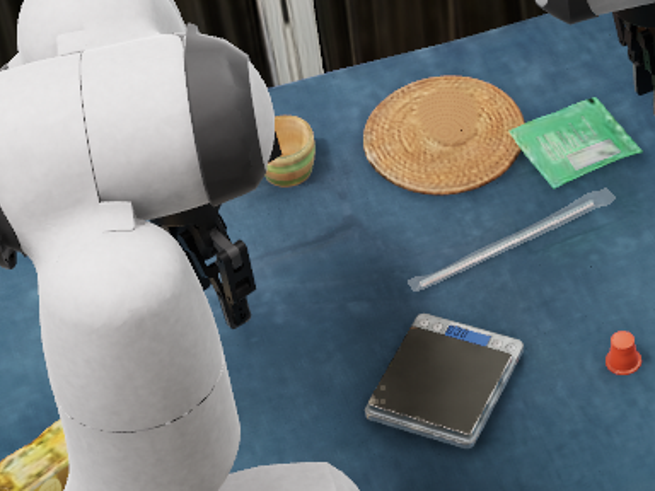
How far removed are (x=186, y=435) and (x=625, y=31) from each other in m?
0.88

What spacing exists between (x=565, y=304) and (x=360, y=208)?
0.23 m

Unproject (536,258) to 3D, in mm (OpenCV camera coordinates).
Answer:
(192, 12, 2337)

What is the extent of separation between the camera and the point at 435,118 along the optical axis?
8.082ft

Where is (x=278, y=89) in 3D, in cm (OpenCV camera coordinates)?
(-4.8, -15.5, 252.1)

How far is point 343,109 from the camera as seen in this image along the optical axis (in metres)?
2.50

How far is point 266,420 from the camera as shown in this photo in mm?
2245

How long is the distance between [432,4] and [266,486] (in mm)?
1063

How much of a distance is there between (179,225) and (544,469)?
1.241 feet

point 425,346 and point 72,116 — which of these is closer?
point 72,116

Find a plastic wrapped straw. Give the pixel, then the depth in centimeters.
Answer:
(573, 212), 236.3 centimeters

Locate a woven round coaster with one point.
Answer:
(459, 121)

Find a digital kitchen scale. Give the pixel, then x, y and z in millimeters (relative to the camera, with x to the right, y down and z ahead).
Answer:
(454, 394), at (111, 130, 2217)

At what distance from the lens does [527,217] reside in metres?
2.37

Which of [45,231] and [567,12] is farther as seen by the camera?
[567,12]

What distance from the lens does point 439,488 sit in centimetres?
217.4

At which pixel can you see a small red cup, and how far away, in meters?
(620, 358), 2.225 meters

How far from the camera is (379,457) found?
2203mm

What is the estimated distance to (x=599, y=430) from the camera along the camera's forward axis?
219.7 cm

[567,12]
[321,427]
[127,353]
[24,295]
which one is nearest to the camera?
[127,353]

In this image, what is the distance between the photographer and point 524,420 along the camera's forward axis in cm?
221.3

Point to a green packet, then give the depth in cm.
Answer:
[582, 123], 243.8 cm
